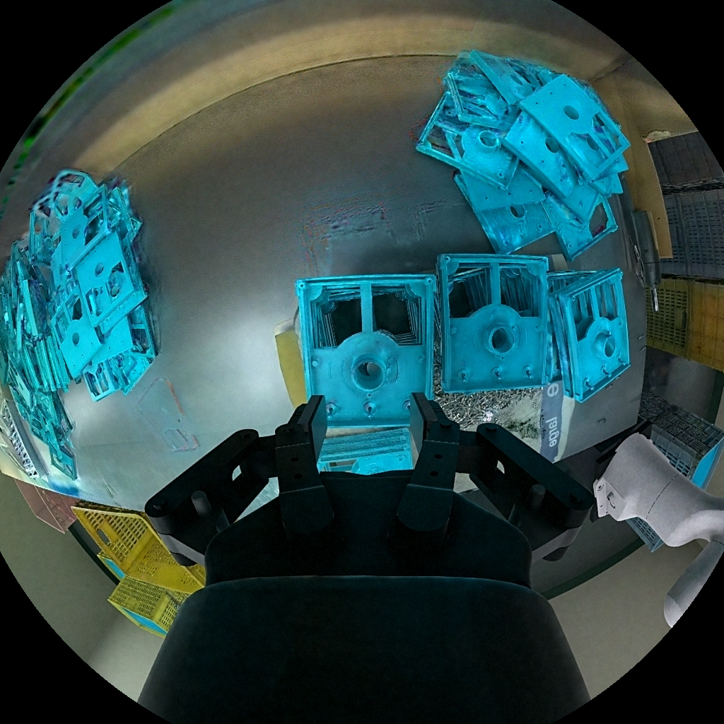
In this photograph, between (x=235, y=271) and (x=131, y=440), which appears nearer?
(x=235, y=271)

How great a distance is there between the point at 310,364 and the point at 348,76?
1.278 feet

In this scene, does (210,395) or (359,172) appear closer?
(359,172)

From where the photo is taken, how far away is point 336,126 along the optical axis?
266 mm

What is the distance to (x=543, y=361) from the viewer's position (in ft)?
0.692

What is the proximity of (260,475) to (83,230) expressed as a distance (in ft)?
1.495

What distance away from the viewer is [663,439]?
70.0cm

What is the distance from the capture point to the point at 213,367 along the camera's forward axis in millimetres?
351

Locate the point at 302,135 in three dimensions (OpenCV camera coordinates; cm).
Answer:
(-7.5, -28.6, 26.9)

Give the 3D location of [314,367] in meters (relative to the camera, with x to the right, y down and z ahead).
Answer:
(-0.036, 0.004, 0.211)

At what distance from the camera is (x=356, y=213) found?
0.977 ft

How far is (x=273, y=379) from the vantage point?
1.160 ft

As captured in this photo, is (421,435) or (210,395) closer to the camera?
(421,435)

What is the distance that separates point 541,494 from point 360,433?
0.287 m

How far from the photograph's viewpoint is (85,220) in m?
0.232

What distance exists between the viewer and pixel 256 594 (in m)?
0.023

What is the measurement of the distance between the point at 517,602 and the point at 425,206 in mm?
350

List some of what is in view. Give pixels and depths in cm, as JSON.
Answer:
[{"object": "flat beige sheet", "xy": [563, 405], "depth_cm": 33.7}]
